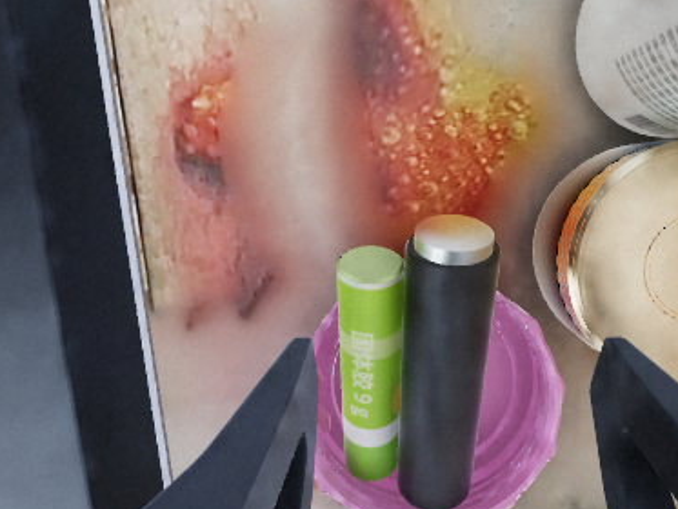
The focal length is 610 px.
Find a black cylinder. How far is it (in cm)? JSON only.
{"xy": [464, 297], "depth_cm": 12.6}
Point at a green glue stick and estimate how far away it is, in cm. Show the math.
Location: (362, 308)
Edge pixels: (339, 346), (401, 346)
Apparent size = 401 - 339 = 62 px
Physical size ≈ 1.4 cm
Distance from the camera = focal length × physical size / apparent size = 610 × 1.4 / 62 = 13.8 cm
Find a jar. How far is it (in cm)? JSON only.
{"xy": [562, 208], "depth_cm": 14.6}
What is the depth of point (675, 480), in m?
0.08
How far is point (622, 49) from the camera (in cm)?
12.9
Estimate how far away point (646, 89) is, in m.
0.13
